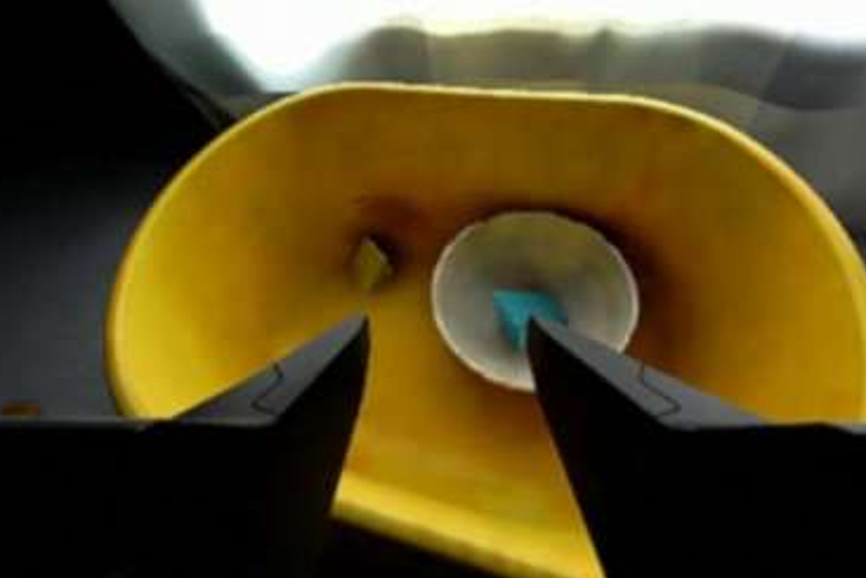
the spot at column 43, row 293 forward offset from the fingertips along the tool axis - 228 mm.
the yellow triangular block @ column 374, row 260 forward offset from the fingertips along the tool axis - 189 mm.
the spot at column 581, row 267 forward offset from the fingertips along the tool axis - 158 mm.
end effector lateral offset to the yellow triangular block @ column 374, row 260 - Left: 48 mm.
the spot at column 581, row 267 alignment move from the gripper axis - Right: 99 mm, then down: 39 mm.
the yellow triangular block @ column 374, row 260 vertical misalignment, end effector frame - Down: 46 mm.
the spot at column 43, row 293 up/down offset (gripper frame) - Down: 97 mm.
